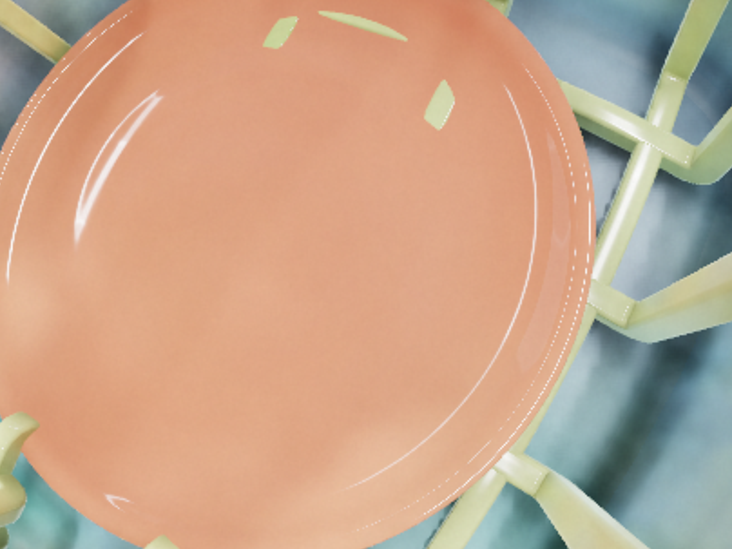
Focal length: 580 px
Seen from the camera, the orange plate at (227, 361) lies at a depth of 0.079 meters.
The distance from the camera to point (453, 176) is 0.081 meters.
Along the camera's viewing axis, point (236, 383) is 0.078 meters out.
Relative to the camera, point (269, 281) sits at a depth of 0.081 meters.
